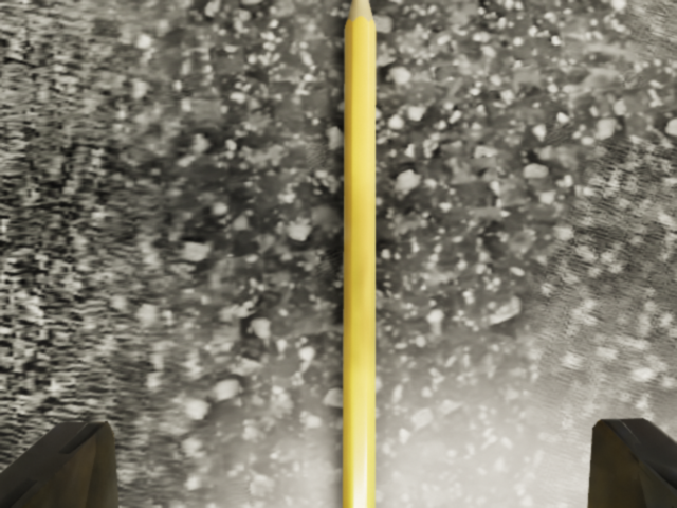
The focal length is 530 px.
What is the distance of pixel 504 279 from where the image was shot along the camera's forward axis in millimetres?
129

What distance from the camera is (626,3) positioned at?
134mm

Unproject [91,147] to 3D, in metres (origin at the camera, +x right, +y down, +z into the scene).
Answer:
(-0.061, -0.026, 0.131)

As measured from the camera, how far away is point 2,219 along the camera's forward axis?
0.129 meters

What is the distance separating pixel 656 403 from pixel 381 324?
0.068 metres

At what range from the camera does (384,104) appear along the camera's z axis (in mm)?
132

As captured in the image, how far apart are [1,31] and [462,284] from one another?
130 millimetres

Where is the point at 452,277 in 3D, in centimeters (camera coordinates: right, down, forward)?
(2.8, 0.6, 12.9)

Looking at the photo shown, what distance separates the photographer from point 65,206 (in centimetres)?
13.0

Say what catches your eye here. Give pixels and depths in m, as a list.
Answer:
- pencil [362,132]: 0.124 m

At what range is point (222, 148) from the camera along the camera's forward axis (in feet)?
0.429

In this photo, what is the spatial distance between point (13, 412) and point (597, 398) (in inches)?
5.48

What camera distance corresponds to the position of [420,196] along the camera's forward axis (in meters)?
0.130

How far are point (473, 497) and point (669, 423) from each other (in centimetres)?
5.0

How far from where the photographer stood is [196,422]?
0.127 meters
